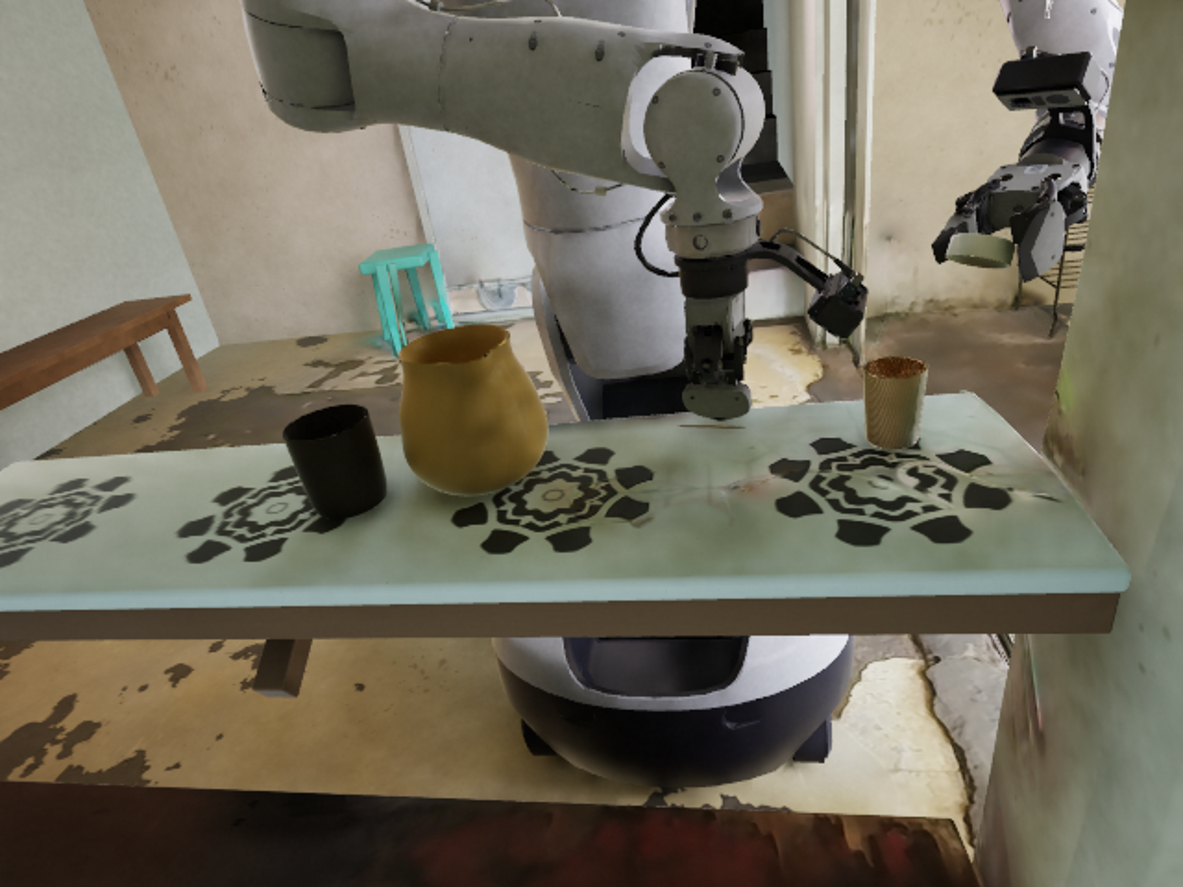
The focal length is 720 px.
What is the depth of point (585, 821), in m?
0.91
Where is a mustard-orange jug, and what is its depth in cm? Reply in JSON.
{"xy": [470, 390], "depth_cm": 57.8}
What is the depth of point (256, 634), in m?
0.58
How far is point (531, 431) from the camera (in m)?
0.61
